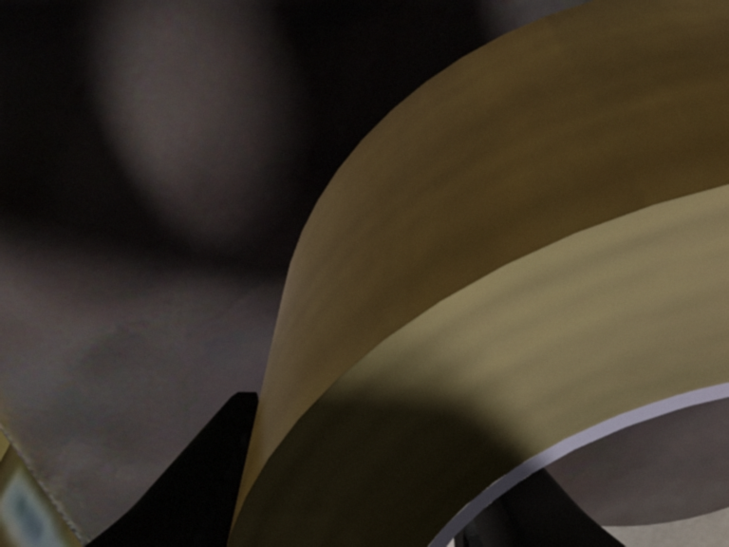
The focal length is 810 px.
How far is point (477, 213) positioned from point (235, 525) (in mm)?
36

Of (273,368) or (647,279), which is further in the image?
(273,368)

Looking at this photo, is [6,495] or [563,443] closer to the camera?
[563,443]

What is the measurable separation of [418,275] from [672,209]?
0.066ft

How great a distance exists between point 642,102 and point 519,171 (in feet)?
0.040

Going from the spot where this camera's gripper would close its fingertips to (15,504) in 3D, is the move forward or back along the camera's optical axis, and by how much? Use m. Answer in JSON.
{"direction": "forward", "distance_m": 0.388}

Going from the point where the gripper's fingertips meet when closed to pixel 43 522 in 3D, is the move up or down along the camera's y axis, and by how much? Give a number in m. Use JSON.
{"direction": "down", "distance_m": 0.141}

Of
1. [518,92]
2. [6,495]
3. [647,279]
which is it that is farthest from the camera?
[6,495]

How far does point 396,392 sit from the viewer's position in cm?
6.5

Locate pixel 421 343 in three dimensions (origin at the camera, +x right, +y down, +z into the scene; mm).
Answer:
(4, 5, 62)

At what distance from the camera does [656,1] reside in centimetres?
8.9

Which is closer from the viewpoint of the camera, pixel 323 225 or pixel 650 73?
pixel 650 73

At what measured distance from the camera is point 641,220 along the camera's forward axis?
56 mm

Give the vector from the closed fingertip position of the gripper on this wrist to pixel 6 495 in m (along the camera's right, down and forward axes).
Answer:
(-0.217, 0.114, 0.380)

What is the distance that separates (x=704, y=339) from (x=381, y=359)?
0.025 m

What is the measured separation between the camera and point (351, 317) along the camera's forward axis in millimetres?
70

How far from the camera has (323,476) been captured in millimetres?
70

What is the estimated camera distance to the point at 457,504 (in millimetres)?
72

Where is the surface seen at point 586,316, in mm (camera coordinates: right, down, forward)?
(17, 3, 60)

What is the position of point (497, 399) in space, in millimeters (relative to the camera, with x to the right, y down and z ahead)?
(11, 10, 65)

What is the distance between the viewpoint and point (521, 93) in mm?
80

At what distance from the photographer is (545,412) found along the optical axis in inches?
2.58

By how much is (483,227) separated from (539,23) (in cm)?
4.1

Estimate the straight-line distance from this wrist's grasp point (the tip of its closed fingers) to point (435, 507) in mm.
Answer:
39

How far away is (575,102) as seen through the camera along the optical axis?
73mm

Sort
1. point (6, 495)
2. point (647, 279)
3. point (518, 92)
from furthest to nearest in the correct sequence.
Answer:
point (6, 495) > point (518, 92) > point (647, 279)

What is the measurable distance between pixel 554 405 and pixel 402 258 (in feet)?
0.058
